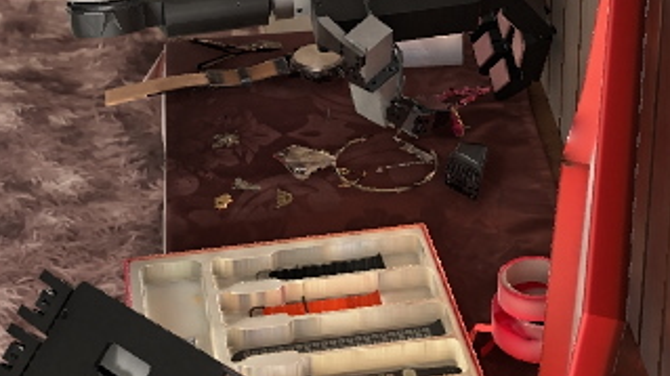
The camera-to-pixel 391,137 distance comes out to 1.5 m.
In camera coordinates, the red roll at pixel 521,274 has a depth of 1.3 m.
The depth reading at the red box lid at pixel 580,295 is 1.2 m.
